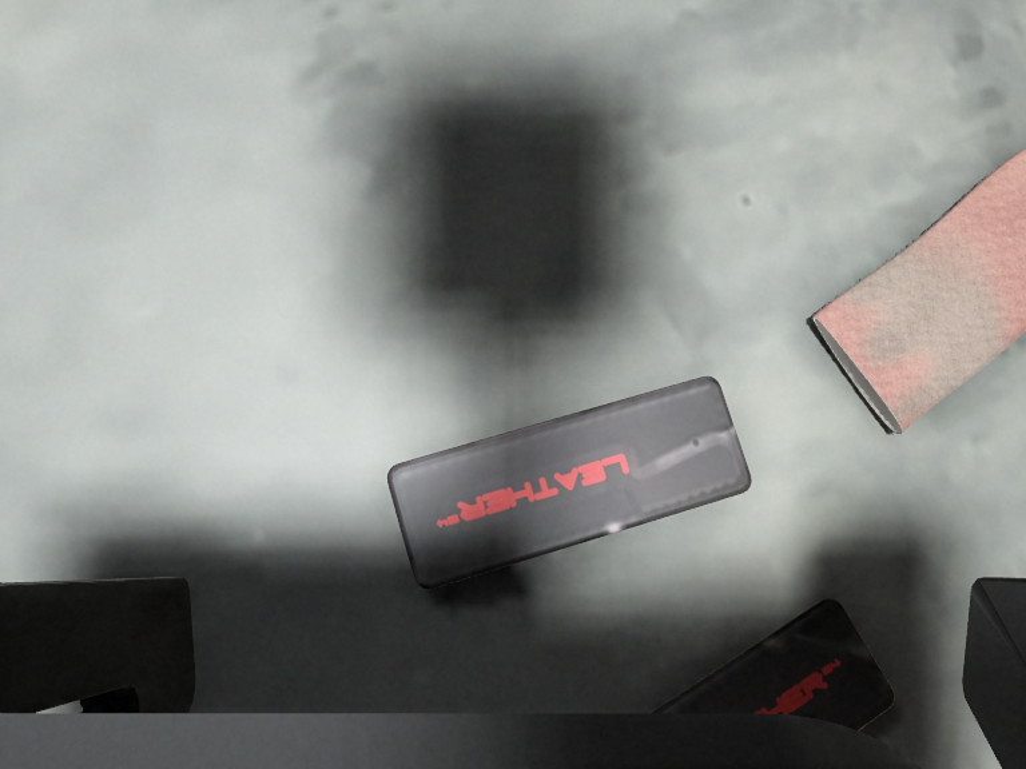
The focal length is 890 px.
Can u tell how long the leather tag at (510,485) is
Measure in m. Number only. 0.066
How far apart, point to point, are the reddish rectangular strip at (890,358) and the leather tag at (510,485)? Measure in m. Number only. 0.077
How wide is the leather tag at (510,485) where the fingers would close on it? Measure in m. Number only. 0.023
